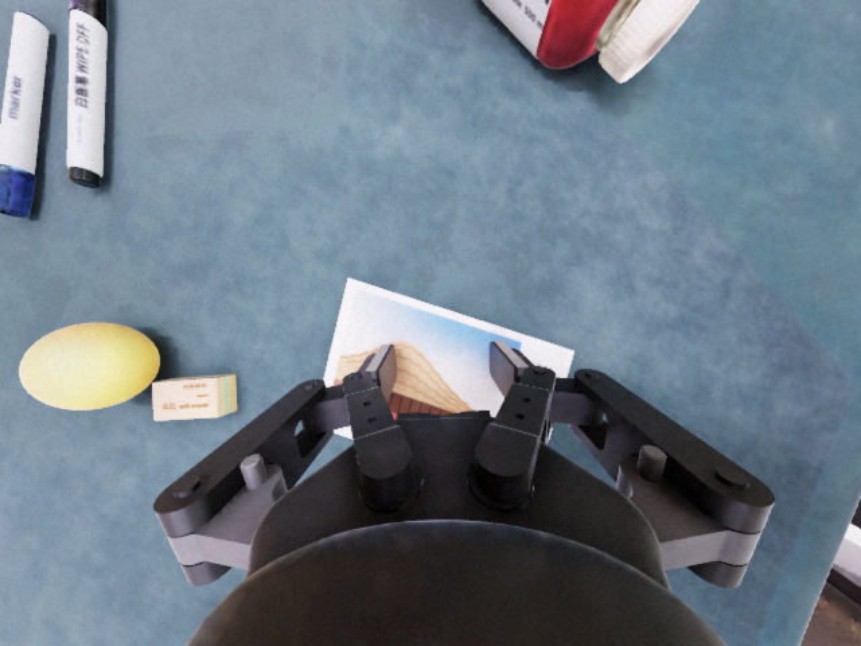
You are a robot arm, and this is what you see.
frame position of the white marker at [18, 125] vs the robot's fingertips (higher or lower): higher
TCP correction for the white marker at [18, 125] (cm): left: 28.8 and up: 14.1
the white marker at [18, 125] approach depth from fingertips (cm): 5.6
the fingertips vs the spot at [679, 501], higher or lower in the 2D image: higher
